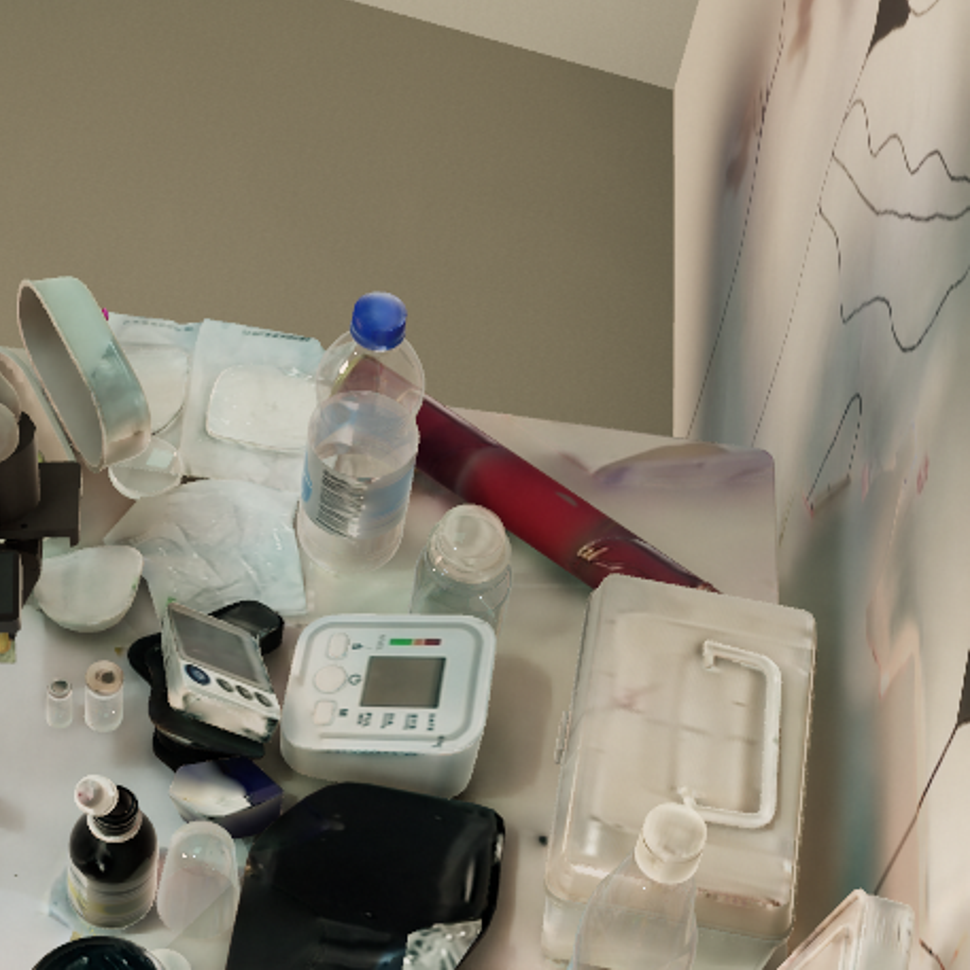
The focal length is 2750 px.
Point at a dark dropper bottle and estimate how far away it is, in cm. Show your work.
Location: (107, 867)
Opposite edges: (68, 857), (158, 857)
Span in the image = 158 - 68 = 90 px
Actual span ~ 5.1 cm
Depth = focal length * actual span / span in the image = 2750 * 5.1 / 90 = 155.8 cm
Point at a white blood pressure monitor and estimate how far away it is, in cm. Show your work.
Location: (423, 726)
Opposite edges: (289, 682), (488, 711)
Span in the image = sqrt((488 - 289)**2 + (711 - 682)**2) = 201 px
Actual span ~ 12.6 cm
Depth = focal length * actual span / span in the image = 2750 * 12.6 / 201 = 172.4 cm
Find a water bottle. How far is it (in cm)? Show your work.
Location: (370, 523)
Opposite edges: (305, 446), (415, 462)
Span in the image = sqrt((415 - 305)**2 + (462 - 446)**2) = 111 px
Actual span ~ 6.8 cm
Depth = focal length * actual span / span in the image = 2750 * 6.8 / 111 = 168.5 cm
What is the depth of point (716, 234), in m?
2.705
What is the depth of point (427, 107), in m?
3.092
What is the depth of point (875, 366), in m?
1.884
